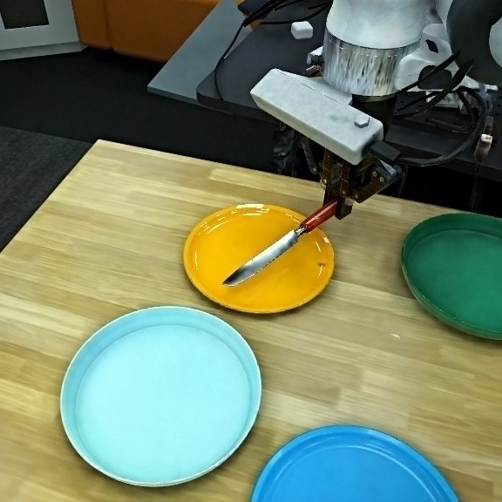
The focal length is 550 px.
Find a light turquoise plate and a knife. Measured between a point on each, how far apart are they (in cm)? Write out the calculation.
Light turquoise plate: at (140, 423), depth ≈ 50.2 cm
Knife: at (266, 256), depth ≈ 61.5 cm
Difference across the image ≈ 19.6 cm
Depth difference = 61.5 − 50.2 = 11.3 cm
Distance = √(difference across the image² + depth difference²) = √(19.6² + 11.3²) = 22.6 cm
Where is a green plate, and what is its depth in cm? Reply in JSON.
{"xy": [496, 262], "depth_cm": 64.8}
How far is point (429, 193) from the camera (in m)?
1.454
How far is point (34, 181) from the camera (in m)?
1.906
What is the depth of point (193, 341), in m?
0.567
